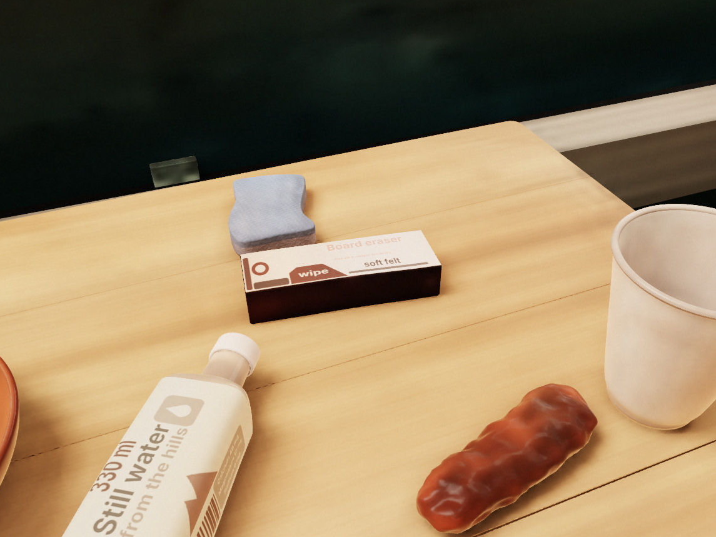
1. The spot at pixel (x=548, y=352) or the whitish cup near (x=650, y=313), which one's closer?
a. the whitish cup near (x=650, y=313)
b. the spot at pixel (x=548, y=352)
a. the whitish cup near (x=650, y=313)
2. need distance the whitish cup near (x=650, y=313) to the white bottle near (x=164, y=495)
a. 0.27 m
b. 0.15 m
a. 0.27 m
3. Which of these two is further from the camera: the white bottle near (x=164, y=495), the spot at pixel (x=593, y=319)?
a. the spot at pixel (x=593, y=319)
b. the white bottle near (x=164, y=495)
a. the spot at pixel (x=593, y=319)
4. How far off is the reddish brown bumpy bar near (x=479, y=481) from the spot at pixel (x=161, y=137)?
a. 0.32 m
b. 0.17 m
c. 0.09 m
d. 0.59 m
d. 0.59 m
